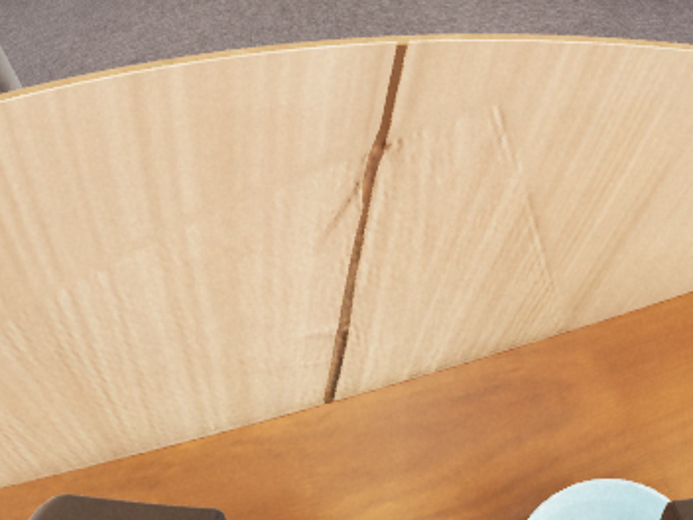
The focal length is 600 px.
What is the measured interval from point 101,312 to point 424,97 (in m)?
0.116

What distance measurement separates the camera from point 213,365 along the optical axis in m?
0.217

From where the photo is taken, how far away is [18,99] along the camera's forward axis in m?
0.115

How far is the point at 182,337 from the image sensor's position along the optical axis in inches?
7.82

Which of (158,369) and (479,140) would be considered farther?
(158,369)

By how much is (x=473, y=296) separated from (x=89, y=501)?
18.9cm

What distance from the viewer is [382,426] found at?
0.823 ft

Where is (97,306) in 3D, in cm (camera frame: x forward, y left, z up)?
(17.5, 7.8, -1.3)

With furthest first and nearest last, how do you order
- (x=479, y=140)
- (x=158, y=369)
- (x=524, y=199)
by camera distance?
(x=158, y=369) > (x=524, y=199) > (x=479, y=140)

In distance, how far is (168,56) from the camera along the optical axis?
70.35 inches

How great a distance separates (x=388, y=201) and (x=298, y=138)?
0.038 metres

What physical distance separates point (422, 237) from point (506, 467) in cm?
11.2

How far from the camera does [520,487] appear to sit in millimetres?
226

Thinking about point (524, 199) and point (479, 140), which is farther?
point (524, 199)

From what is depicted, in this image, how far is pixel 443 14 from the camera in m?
1.735

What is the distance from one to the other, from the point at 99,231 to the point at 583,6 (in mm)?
1950

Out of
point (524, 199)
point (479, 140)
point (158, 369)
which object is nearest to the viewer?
point (479, 140)

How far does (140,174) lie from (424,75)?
0.239ft

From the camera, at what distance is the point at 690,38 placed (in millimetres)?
1584

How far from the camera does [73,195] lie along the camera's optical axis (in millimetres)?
140

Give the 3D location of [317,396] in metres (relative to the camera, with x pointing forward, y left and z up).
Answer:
(0.258, 0.013, -0.060)

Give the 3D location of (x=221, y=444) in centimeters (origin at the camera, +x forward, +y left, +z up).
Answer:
(25.6, 5.8, -8.1)
